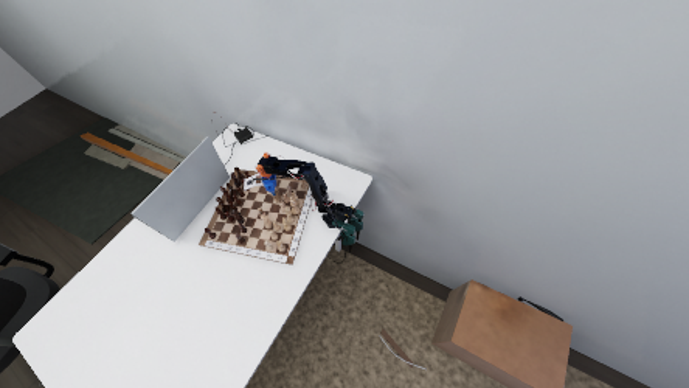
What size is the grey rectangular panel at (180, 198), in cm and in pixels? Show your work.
Physical span ≈ 35.0 cm
Endpoints: (152, 227), (220, 159)
Span in pixels = √((220 - 152)² + (227 - 159)²) = 96 px
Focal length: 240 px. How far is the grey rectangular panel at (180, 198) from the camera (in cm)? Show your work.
Depth = focal length × physical span / span in pixels = 240 × 35.0 / 96 = 87.5 cm
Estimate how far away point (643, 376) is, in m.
1.077
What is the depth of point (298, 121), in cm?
97.8
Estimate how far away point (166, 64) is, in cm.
117.0
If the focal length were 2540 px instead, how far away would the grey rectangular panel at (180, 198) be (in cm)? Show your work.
Depth = focal length × physical span / span in pixels = 2540 × 35.0 / 96 = 926.0 cm
